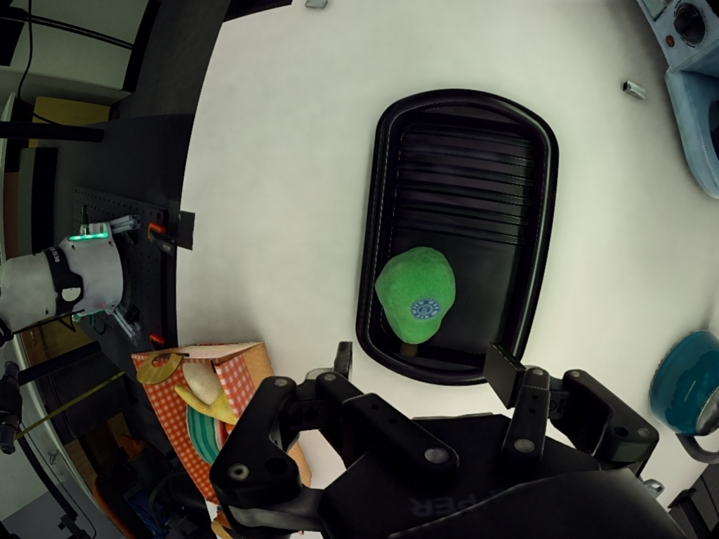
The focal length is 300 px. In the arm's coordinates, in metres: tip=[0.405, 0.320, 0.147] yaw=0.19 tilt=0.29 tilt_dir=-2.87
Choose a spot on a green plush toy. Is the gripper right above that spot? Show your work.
Green plush toy: pixel (419, 278)
Spot straight below the gripper: (427, 317)
Error right in the image ≈ -0.008 m
Error up in the image ≈ 0.031 m
Image right, in the arm's axes = (cos(yaw), sin(yaw)) = (cos(0.19), sin(0.19)) = (0.982, 0.189)
Image up, in the arm's axes = (-sin(yaw), cos(yaw)) = (-0.189, 0.982)
Move = error right × image right + error up × image up = -0.008 × (0.982, 0.189) + 0.031 × (-0.189, 0.982) = (-0.014, 0.029) m
New position = tip + move = (0.405, 0.320) + (-0.014, 0.029) = (0.391, 0.349) m
Length of the move = √((-0.014)² + 0.029²) = 0.032 m
Lined up (within 0.02 m)? 0.032 ≥ 0.02, so no
